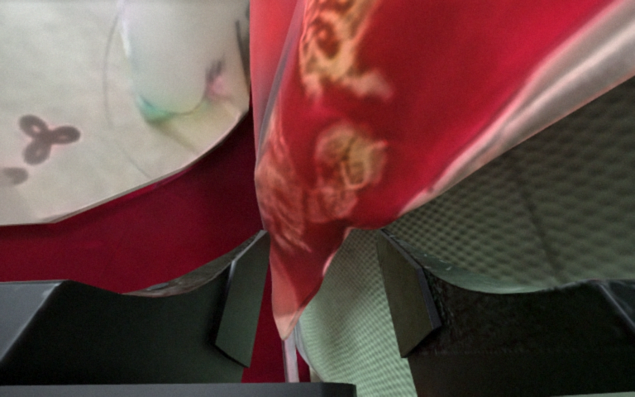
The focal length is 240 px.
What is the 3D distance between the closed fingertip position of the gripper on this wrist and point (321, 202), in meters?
0.032

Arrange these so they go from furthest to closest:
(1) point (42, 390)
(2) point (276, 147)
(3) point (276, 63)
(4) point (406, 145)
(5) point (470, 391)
(3) point (276, 63) > (2) point (276, 147) > (4) point (406, 145) > (5) point (470, 391) > (1) point (42, 390)

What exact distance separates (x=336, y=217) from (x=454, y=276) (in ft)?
0.332

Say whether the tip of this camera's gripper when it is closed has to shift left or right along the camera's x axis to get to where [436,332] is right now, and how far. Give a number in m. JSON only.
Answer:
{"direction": "right", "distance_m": 0.037}

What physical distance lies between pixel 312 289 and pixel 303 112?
0.595 feet

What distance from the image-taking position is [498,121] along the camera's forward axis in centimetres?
7.9

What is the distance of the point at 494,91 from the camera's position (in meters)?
0.082

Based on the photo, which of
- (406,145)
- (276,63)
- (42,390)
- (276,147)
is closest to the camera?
(42,390)

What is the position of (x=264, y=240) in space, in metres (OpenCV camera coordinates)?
(-0.030, 0.023, 0.135)

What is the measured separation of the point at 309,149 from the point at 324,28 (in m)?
0.062

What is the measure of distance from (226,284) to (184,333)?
2.6cm

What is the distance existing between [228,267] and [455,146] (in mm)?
99

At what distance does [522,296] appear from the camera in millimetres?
45

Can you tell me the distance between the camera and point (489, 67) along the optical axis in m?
0.081

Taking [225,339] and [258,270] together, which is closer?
[225,339]

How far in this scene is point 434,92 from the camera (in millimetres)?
97

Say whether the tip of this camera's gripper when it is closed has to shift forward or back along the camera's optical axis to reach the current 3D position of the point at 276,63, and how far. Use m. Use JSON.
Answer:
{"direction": "forward", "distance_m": 0.065}

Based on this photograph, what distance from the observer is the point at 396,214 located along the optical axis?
133mm

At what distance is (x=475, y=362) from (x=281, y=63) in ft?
0.673

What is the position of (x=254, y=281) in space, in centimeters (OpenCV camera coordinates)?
(-3.0, 4.0, 11.6)

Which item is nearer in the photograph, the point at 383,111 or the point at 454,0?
the point at 454,0

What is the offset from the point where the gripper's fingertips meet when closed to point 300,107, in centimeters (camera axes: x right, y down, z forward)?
(-1.2, -7.1, 0.2)

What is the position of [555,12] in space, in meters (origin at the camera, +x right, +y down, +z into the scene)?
(0.067, -0.052, 0.068)

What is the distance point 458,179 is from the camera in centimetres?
9.8

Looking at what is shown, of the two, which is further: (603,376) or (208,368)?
(208,368)

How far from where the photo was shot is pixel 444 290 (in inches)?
2.86

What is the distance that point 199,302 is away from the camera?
0.070 m
